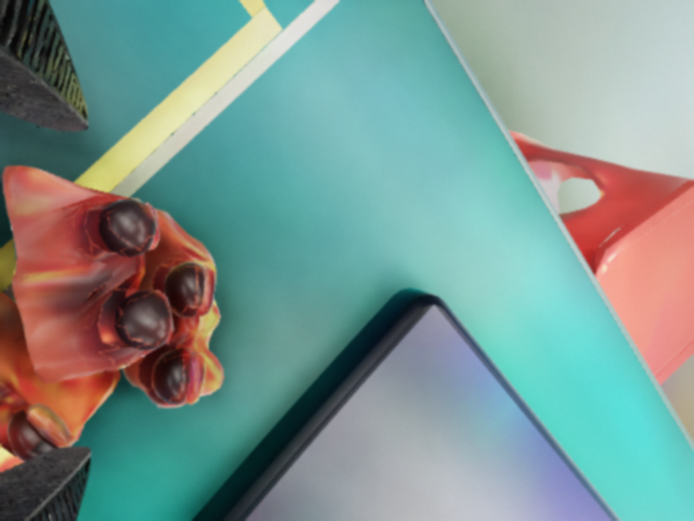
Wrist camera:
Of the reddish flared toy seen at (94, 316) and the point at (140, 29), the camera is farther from the point at (140, 29).
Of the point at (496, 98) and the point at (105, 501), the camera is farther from the point at (496, 98).
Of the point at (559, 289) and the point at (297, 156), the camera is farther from the point at (559, 289).
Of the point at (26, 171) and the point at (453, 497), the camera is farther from the point at (453, 497).
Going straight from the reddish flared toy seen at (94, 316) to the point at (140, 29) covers 11.2 cm.
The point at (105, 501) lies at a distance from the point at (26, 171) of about 14.1 cm.
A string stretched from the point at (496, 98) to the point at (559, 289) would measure 102.0 cm.
